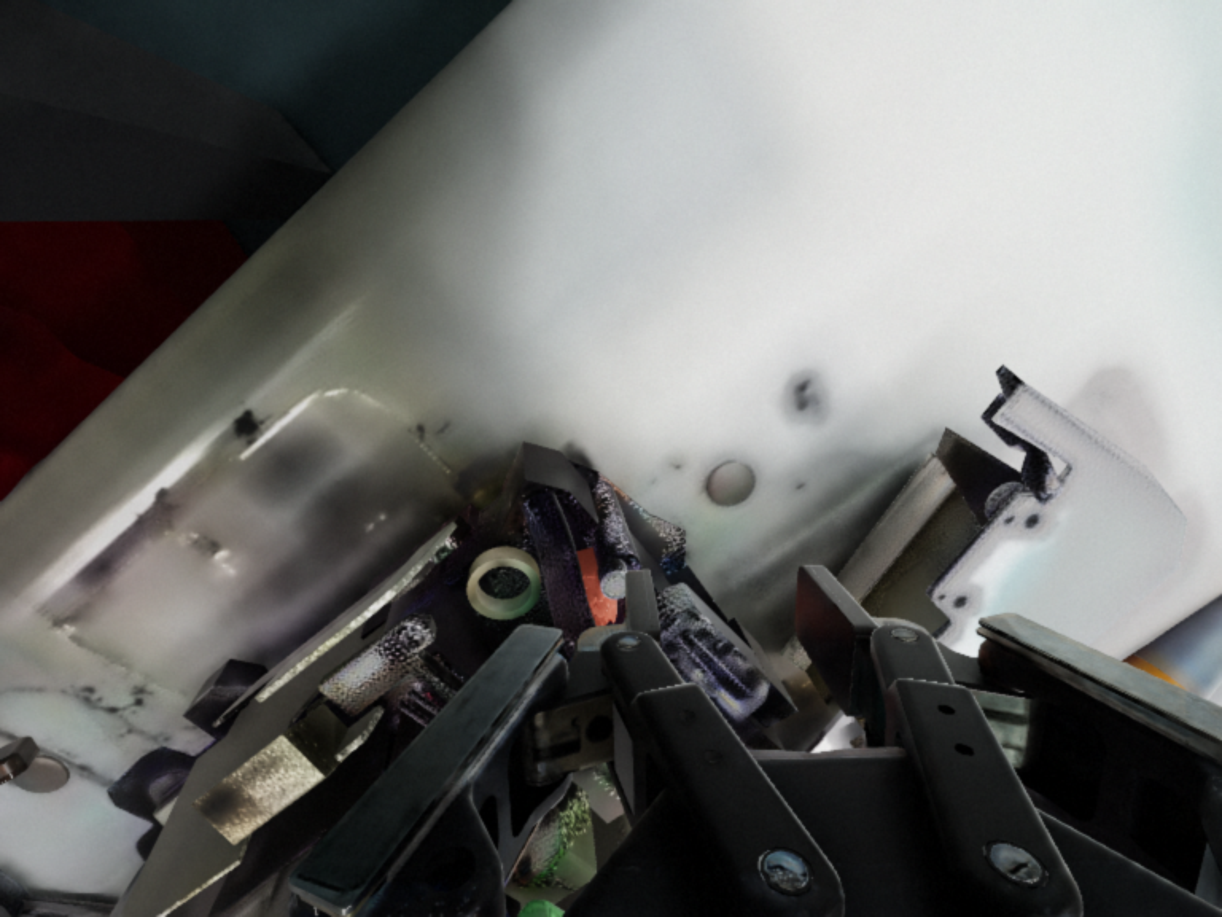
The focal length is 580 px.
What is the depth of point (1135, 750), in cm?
9.1
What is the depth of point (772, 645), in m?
0.380
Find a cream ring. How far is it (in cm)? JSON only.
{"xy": [514, 608], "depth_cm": 26.8}
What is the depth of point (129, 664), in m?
0.315
